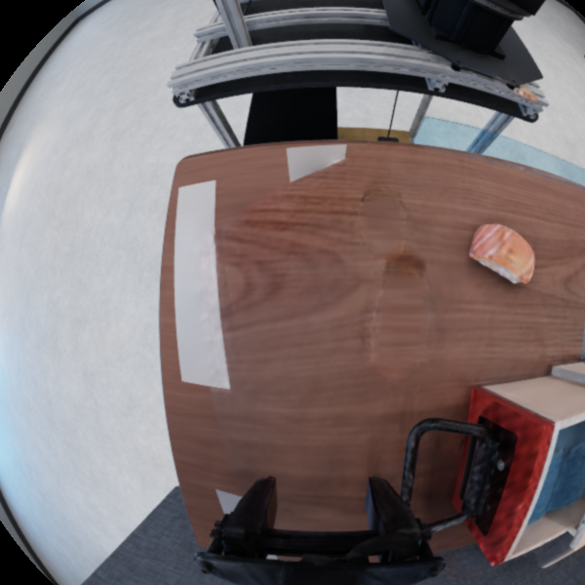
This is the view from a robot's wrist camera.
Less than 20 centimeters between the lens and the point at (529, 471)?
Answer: yep
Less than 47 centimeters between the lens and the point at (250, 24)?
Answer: yep
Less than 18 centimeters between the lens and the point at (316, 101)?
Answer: nope
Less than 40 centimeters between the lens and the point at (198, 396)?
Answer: yep
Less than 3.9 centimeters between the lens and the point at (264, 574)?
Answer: nope
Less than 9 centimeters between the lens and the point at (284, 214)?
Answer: nope
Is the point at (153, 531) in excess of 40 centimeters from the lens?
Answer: nope
